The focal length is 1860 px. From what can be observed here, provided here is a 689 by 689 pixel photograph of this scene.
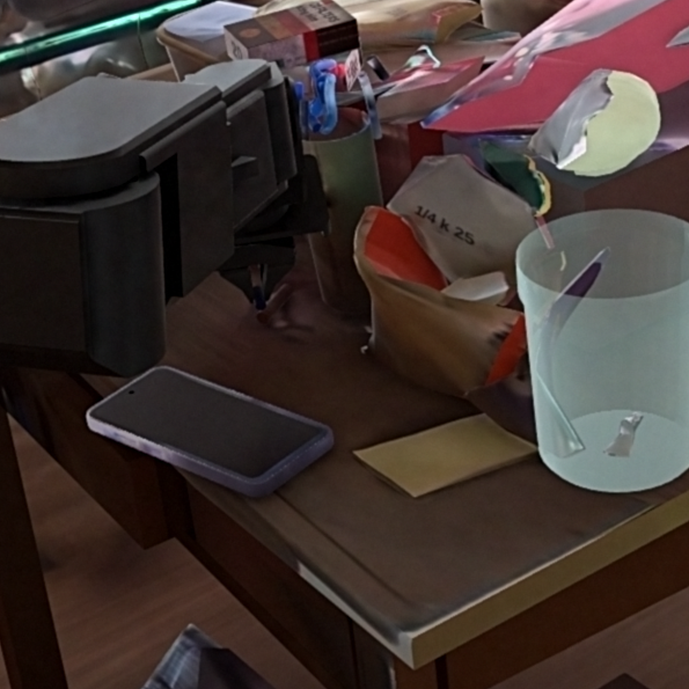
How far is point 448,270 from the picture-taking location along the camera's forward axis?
1291 mm

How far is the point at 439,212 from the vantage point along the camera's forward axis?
4.247ft

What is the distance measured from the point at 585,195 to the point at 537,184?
0.035 meters

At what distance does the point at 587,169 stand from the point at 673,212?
0.117m

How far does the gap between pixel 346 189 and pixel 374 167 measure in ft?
0.096

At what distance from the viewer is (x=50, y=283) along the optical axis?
2.726 ft

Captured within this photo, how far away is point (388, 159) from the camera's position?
138.3 cm

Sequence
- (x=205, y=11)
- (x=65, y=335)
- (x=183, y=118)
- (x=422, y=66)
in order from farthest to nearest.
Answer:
(x=205, y=11), (x=422, y=66), (x=183, y=118), (x=65, y=335)

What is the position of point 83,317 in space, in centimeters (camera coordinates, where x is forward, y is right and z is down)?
(83.3, -11.7, -1.2)

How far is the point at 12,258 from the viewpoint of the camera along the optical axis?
83.2 cm

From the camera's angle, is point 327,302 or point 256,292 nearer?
point 256,292

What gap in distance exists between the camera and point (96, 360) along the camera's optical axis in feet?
2.786

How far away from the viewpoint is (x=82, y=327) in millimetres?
834

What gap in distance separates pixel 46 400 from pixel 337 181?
28.2cm

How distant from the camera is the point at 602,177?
125.0cm

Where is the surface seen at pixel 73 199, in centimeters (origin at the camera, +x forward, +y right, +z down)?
(83.8, -12.2, -6.5)

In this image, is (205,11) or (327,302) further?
(205,11)
